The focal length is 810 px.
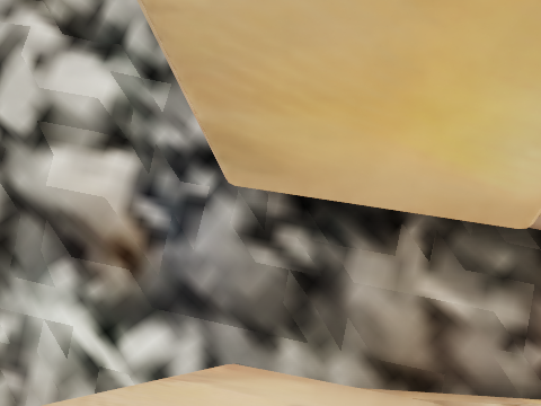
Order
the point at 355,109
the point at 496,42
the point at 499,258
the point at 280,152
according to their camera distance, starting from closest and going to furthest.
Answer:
the point at 496,42 → the point at 355,109 → the point at 280,152 → the point at 499,258

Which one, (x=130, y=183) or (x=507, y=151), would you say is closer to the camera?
(x=507, y=151)

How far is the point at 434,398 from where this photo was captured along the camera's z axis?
142 millimetres

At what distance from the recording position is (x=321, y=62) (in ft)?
0.279

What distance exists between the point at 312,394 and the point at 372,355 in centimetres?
4.7

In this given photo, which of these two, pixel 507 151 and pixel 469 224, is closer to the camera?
pixel 507 151

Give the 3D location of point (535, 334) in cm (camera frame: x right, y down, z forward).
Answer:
(5.2, 2.6, 15.7)

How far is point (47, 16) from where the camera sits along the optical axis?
189 mm

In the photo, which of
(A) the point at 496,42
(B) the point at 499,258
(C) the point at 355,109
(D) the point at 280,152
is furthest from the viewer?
(B) the point at 499,258

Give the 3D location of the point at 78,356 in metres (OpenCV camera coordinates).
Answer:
(-0.040, 0.032, 0.172)

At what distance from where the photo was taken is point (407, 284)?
0.160m

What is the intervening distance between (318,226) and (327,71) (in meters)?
0.085

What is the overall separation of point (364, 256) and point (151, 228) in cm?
4.6

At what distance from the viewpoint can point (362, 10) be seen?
0.234 ft

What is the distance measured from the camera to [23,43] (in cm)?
18.6

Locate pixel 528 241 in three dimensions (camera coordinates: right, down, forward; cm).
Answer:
(5.1, 0.8, 16.0)

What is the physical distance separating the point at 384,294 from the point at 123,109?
7.0 centimetres

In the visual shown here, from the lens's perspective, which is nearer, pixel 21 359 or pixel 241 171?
pixel 241 171

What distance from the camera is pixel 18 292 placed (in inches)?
7.08

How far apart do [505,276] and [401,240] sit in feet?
0.071

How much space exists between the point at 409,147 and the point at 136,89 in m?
0.089

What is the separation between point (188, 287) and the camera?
0.569 feet

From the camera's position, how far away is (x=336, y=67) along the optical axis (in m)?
0.086
